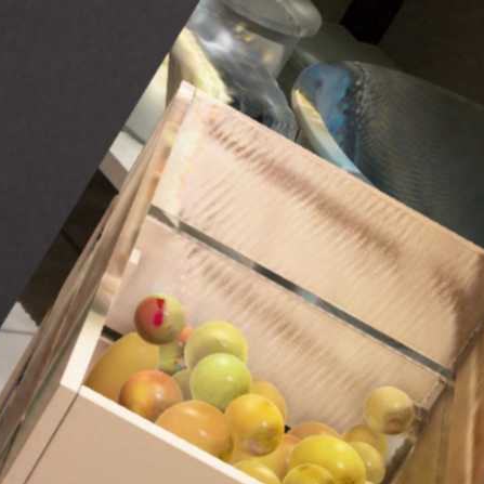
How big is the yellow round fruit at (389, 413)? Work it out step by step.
True size ≈ 3.3 cm
Opposite edges: (389, 386), (389, 435)
Size in the image = 435 − 386 = 49 px
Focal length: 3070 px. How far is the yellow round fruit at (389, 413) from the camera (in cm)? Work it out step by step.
Depth = focal length × true size / size in the image = 3070 × 3.3 / 49 = 206.8 cm
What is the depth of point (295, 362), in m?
2.137
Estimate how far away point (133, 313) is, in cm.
213.1
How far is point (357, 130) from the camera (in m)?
2.421
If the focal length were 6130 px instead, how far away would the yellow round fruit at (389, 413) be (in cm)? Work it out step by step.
Depth = focal length × true size / size in the image = 6130 × 3.3 / 49 = 412.8 cm
